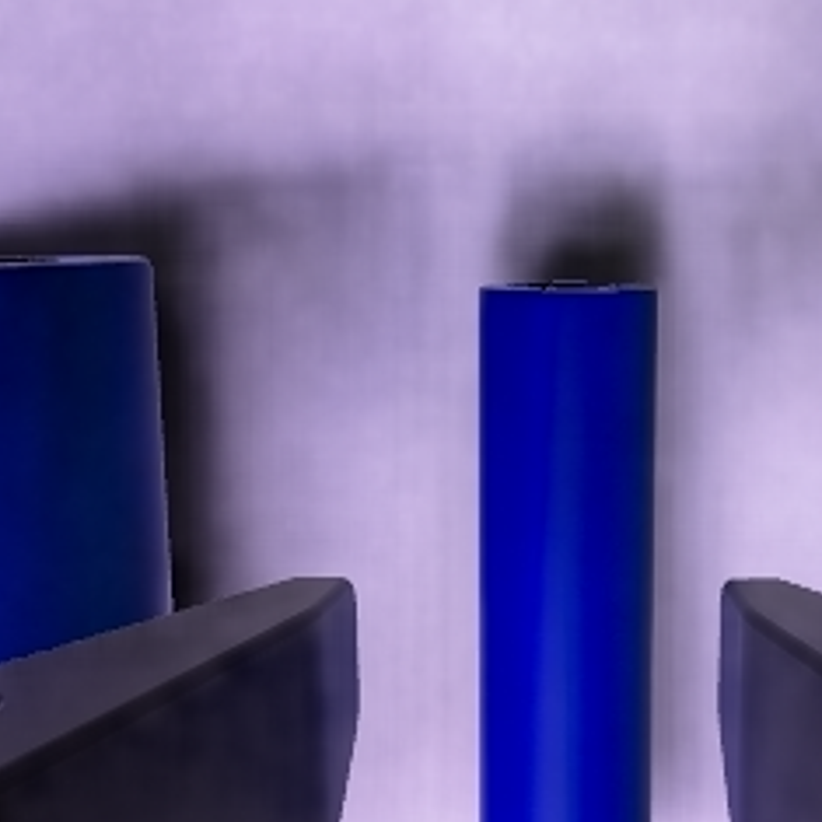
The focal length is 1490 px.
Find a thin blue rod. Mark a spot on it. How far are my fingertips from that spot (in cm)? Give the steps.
Where the fingertips would meet: pixel (539, 660), depth ≈ 10.3 cm
Thin blue rod: pixel (575, 599), depth ≈ 11.7 cm
Ahead = object depth - fingertip depth = 11.7 - 10.3 = 1.4 cm
Right of the fingertips ≈ 0.2 cm
Down from the fingertips ≈ -0.2 cm
Distance = sqrt(ahead^2 + right^2 + down^2) = sqrt(1.4^2 + 0.2^2 + (-0.2)^2) = 1.4 cm
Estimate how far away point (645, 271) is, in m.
0.128
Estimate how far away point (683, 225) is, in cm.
12.8
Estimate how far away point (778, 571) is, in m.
0.131
